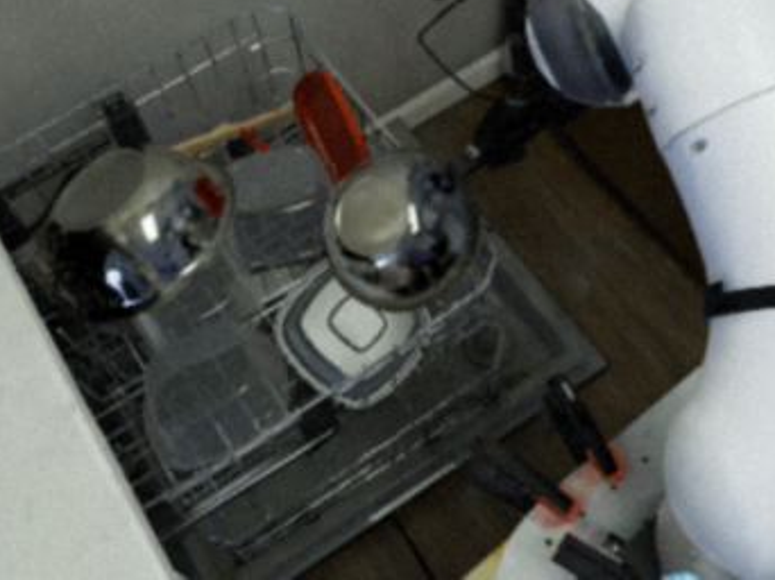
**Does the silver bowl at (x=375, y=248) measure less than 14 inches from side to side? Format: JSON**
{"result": true}

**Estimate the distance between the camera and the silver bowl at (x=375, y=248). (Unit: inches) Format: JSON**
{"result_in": 42.4}

